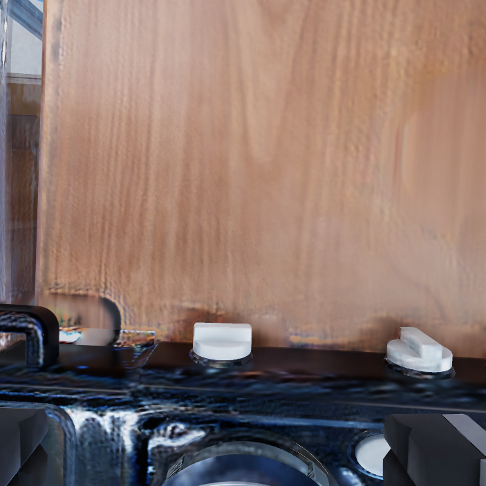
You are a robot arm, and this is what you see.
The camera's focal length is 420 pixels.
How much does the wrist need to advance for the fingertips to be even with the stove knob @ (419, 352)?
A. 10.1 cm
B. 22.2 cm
A

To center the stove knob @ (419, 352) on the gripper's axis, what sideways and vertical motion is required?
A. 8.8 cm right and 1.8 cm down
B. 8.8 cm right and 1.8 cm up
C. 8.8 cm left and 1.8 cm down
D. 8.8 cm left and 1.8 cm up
A

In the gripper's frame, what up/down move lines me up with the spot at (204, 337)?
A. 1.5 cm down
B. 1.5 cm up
A

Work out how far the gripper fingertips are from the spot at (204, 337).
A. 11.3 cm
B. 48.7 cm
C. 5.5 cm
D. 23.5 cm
A

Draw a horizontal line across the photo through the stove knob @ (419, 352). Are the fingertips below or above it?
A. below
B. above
A

